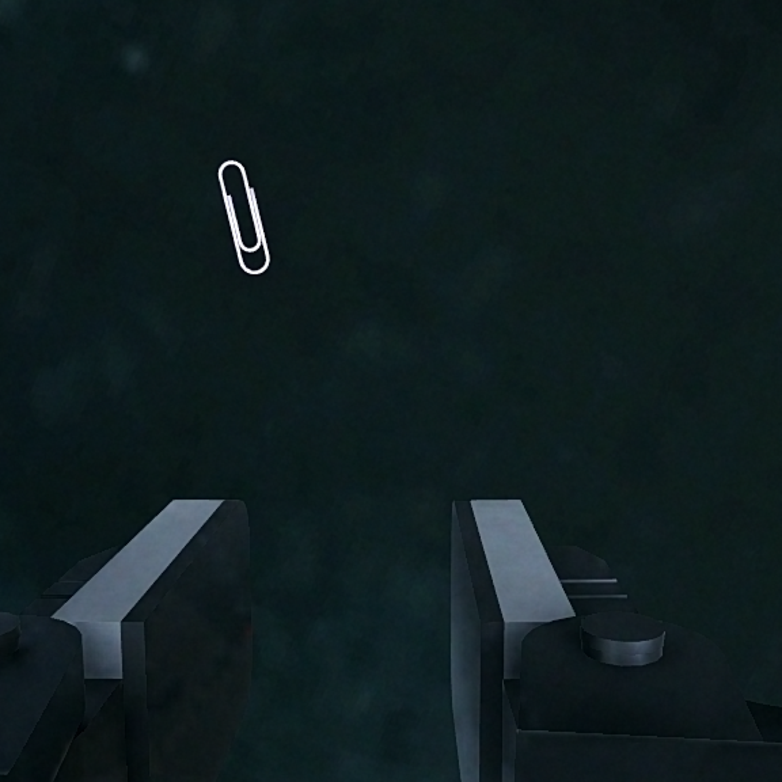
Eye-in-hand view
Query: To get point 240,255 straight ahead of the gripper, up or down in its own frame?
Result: Up.
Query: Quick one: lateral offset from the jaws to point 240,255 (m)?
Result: Left 0.037 meters.
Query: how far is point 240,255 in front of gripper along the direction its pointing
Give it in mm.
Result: 161 millimeters.
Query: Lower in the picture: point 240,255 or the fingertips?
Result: The fingertips.
